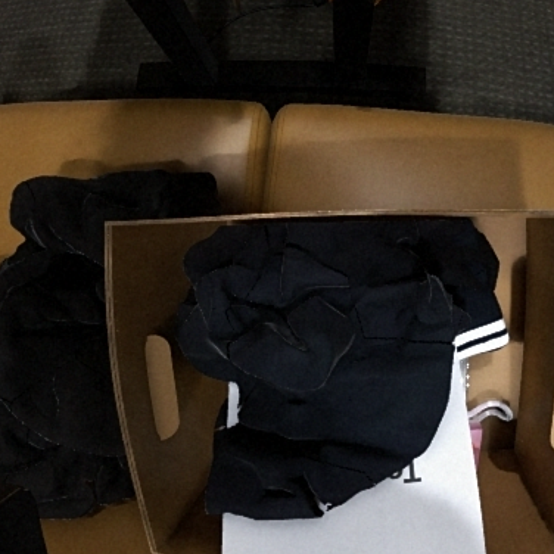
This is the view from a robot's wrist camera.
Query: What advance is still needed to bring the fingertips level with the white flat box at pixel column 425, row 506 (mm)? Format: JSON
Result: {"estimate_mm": 298}
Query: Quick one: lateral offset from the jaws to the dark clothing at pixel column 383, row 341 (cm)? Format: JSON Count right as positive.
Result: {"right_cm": 4}
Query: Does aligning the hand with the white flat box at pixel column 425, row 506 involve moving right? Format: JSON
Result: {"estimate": true}
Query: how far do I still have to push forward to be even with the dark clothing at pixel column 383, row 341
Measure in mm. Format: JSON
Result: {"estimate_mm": 342}
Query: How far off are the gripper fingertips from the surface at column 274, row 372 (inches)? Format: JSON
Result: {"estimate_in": 11}
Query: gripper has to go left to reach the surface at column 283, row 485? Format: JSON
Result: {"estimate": true}
